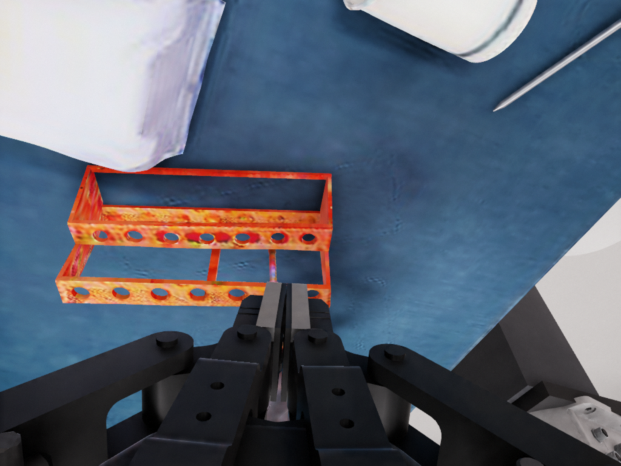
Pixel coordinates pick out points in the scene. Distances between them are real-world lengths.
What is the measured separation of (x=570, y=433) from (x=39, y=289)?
608 millimetres

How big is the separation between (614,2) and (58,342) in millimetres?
547

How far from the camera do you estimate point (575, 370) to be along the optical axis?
66.5cm

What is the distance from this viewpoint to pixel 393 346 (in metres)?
0.11

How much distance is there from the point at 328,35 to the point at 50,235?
0.904ft

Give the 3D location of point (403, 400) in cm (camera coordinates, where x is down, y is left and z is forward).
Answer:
(3.9, -2.1, 10.8)

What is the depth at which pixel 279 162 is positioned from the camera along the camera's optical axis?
0.36m

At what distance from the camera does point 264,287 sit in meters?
0.32

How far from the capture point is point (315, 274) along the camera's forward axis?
437 millimetres

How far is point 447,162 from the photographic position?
0.37 meters

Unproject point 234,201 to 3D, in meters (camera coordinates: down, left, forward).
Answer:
(-0.025, 0.061, 0.378)

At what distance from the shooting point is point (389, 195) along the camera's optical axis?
15.11 inches

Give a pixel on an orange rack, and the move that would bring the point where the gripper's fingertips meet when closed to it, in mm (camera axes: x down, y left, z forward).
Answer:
[162,222], offset (-35, 93, 168)

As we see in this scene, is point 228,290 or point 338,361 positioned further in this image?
point 228,290

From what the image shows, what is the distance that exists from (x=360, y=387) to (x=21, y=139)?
0.27m

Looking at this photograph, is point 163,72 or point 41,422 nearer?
point 41,422

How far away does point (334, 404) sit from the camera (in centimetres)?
8.3

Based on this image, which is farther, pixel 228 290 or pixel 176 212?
pixel 176 212
